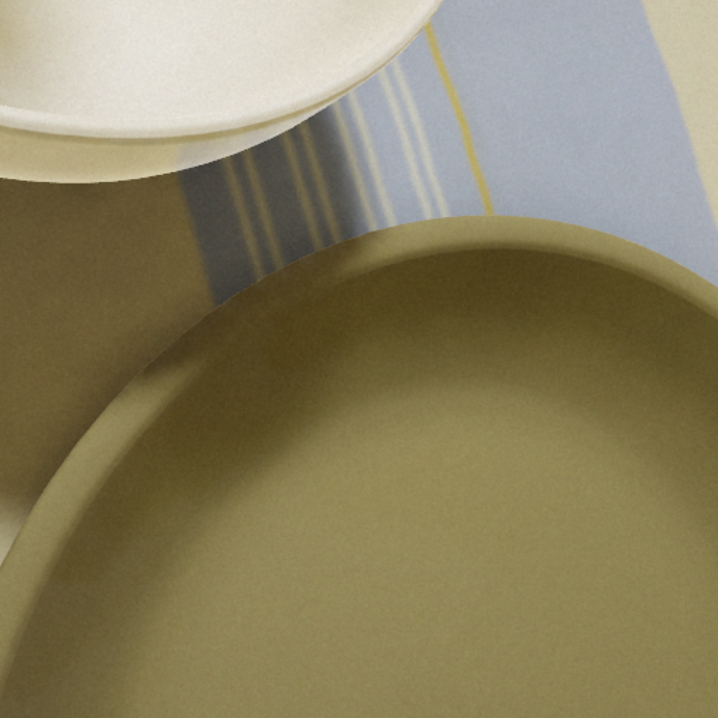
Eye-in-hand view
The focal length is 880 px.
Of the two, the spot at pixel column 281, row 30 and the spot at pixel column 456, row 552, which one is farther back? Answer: the spot at pixel column 456, row 552
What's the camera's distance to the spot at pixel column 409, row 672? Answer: roughly 17.8 centimeters
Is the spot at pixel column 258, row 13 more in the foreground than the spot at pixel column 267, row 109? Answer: no
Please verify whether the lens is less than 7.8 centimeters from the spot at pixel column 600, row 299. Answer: no
